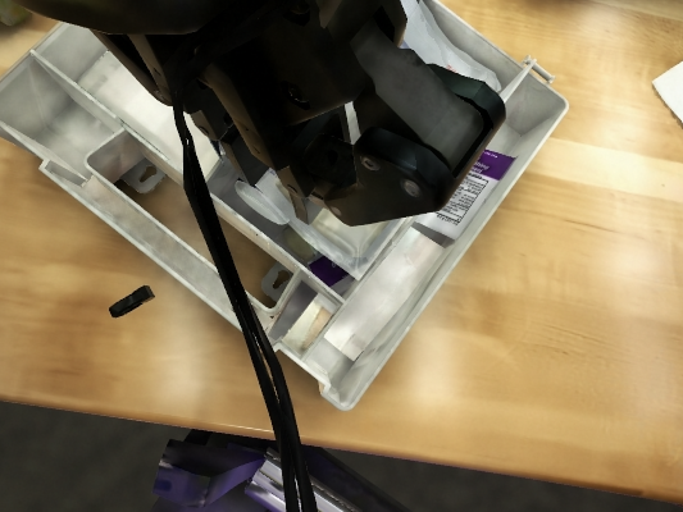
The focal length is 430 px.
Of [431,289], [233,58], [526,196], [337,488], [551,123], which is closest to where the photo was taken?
[233,58]

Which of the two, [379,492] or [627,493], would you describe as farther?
[379,492]

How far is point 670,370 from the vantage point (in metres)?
0.266

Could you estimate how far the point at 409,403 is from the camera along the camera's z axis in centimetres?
24.3

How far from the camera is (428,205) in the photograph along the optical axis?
9.1 centimetres

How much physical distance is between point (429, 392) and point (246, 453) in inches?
5.86

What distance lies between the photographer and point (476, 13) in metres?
0.288

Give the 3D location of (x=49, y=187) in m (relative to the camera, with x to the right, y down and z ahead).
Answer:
(-0.162, -0.038, 0.236)

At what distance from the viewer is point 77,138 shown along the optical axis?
23.9cm

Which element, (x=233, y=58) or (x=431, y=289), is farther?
(x=431, y=289)

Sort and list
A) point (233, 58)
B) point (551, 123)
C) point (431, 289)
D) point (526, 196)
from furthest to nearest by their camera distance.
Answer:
point (526, 196), point (551, 123), point (431, 289), point (233, 58)

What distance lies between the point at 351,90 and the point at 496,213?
20.9cm

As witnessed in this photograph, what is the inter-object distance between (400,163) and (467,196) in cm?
17.4

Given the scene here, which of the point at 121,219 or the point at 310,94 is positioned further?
the point at 121,219

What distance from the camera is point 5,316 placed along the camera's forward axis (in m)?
0.223

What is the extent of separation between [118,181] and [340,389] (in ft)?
0.555

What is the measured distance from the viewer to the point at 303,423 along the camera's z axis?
23.4 centimetres

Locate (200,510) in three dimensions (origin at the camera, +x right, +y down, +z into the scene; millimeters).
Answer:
(-114, 206, 347)

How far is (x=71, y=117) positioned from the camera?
24.1 cm

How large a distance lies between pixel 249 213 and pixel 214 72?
0.159 meters

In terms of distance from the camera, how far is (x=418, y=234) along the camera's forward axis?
25.1 cm

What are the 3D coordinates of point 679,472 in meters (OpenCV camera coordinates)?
(0.196, 0.126, 0.257)

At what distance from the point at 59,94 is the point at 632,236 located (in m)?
0.347
